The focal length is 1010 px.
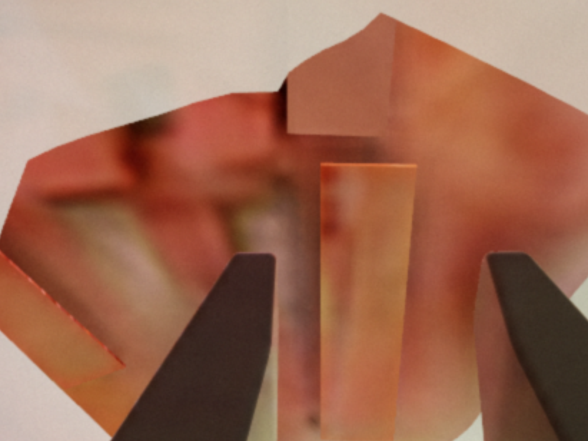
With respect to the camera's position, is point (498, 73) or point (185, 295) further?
point (185, 295)

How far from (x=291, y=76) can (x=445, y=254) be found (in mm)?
35

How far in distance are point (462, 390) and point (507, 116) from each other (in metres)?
0.042

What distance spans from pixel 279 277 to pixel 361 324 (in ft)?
0.037

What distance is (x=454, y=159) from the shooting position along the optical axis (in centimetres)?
10.9

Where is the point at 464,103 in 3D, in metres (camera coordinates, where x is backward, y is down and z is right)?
(-0.104, -0.012, 0.018)

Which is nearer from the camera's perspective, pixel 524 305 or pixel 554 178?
pixel 524 305

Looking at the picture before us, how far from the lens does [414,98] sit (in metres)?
0.103

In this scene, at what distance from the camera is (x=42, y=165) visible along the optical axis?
4.37 inches

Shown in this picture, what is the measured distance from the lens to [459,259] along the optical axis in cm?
11.9

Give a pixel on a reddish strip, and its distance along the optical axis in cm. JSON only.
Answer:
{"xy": [349, 269], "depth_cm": 11.3}

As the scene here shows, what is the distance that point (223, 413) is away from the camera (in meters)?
0.076

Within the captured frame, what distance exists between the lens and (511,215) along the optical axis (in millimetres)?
115

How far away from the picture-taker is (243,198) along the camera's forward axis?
0.375 feet

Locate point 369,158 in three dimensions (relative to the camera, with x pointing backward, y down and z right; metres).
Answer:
(-0.110, -0.007, 0.008)

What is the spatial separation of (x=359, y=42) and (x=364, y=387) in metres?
0.052

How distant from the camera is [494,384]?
91 mm
